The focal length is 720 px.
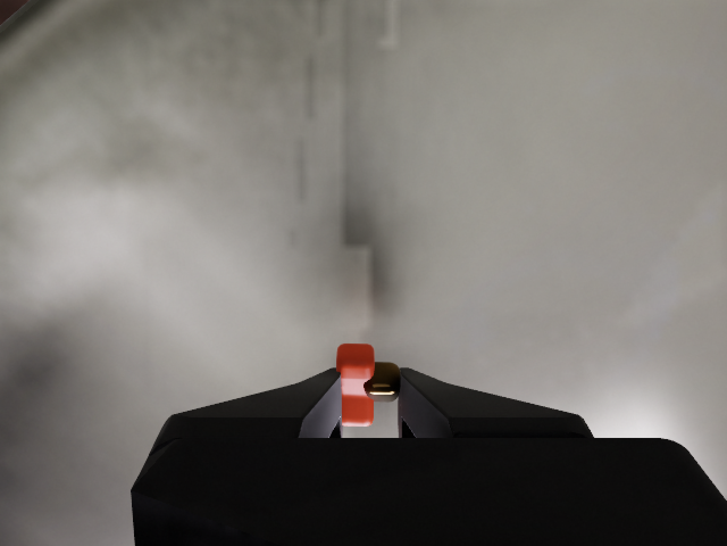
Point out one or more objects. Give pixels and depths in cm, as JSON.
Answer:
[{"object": "small block", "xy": [359, 379], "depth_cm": 16.0}]

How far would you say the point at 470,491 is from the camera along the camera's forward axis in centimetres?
8.5

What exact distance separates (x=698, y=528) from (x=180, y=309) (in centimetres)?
12.9

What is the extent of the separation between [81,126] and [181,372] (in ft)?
0.219

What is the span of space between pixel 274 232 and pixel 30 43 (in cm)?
6.2

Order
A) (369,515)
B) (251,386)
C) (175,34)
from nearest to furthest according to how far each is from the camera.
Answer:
(369,515), (175,34), (251,386)

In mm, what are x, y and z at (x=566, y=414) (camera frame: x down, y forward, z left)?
(19, 99, -28)

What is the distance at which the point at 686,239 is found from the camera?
0.160 meters

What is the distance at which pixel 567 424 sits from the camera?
0.311ft

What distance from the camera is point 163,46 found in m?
0.142

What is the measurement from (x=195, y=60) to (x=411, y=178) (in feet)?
0.165

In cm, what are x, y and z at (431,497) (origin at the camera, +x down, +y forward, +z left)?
(2.6, 8.5, -0.8)

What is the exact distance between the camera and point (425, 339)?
0.177 meters

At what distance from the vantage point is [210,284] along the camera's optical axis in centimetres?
17.1

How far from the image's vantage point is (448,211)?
0.521 ft

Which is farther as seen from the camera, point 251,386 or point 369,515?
point 251,386

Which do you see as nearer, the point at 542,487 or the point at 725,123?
the point at 542,487

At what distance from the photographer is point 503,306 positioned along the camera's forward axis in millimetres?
171
